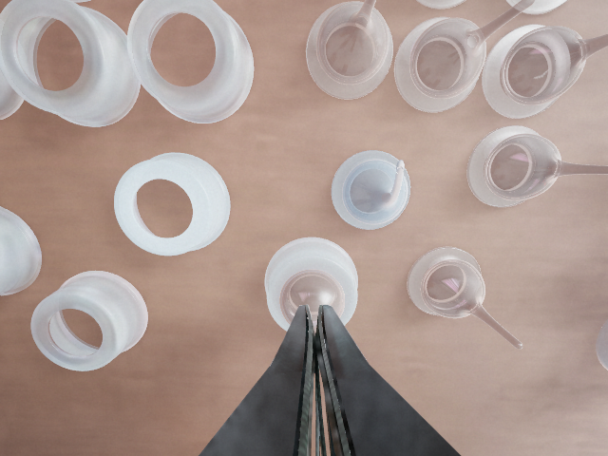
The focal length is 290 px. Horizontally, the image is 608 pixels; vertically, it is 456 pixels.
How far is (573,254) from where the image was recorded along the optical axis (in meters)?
0.136

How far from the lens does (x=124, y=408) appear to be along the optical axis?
15.5cm

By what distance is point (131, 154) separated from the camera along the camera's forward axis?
0.126m

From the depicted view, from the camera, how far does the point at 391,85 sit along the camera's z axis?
119 millimetres

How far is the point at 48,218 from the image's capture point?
0.433 feet

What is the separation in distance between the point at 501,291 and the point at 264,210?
121mm

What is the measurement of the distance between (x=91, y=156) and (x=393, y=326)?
161 mm

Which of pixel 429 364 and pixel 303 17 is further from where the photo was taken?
pixel 429 364

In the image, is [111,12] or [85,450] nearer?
[111,12]

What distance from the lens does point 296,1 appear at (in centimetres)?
11.3

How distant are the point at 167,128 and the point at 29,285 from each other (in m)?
0.104

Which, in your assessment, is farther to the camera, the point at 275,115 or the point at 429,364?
the point at 429,364

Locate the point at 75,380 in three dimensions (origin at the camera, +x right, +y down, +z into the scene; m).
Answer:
(-0.120, 0.080, 0.151)

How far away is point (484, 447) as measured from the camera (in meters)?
0.161

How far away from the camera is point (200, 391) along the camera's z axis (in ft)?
0.501

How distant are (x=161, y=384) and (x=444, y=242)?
0.161 m

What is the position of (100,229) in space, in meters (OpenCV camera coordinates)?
(-0.094, 0.001, 0.133)
